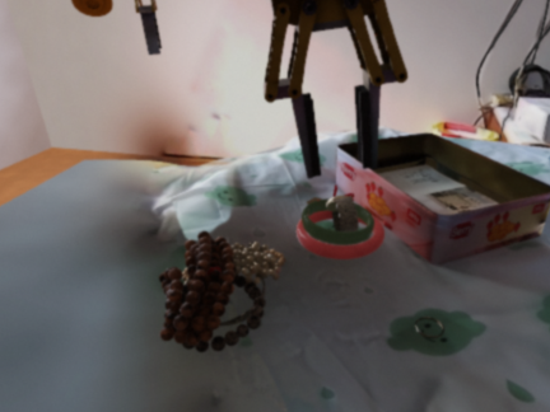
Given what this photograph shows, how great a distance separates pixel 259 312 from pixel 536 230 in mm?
298

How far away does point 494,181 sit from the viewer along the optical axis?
1.490 ft

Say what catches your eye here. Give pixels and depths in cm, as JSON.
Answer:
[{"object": "white bead bracelet", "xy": [253, 258], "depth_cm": 32.5}, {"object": "green bangle", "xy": [308, 210], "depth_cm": 39.9}, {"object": "pink bangle", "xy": [341, 254], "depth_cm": 36.0}, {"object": "dark bead bracelet", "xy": [257, 313], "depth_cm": 28.7}, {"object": "open tin box", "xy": [500, 230], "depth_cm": 37.5}]

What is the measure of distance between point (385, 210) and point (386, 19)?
0.193m

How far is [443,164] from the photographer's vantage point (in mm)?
530

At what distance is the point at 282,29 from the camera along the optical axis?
0.291 metres

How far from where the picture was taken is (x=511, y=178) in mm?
432

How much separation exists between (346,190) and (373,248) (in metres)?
0.141

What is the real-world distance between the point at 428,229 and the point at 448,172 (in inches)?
7.83

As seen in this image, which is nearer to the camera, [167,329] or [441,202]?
[167,329]

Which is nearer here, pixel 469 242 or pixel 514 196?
pixel 469 242

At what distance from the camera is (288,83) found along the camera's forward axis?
31.9cm

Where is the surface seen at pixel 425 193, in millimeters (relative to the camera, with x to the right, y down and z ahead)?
(180, -14, 480)

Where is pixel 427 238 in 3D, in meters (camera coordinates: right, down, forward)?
(0.137, 0.029, 0.362)

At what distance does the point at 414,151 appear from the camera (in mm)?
552

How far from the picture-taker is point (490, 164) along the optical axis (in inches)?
17.94

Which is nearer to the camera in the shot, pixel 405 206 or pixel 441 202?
pixel 405 206

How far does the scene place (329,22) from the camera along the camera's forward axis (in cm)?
29.3
